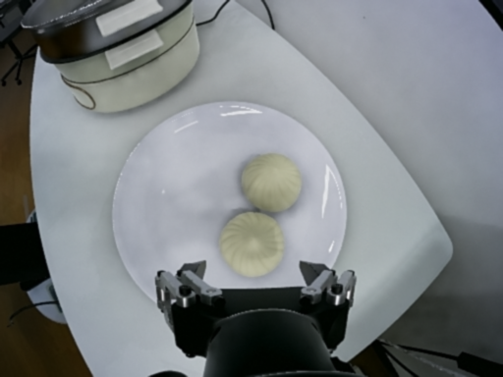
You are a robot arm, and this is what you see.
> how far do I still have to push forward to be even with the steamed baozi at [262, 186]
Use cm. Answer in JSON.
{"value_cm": 6.1}
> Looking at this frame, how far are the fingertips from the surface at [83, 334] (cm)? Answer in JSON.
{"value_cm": 27.8}
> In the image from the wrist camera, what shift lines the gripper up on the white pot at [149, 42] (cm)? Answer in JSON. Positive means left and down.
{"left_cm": 13.1, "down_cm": -25.9}
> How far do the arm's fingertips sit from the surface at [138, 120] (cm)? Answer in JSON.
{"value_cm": 30.7}
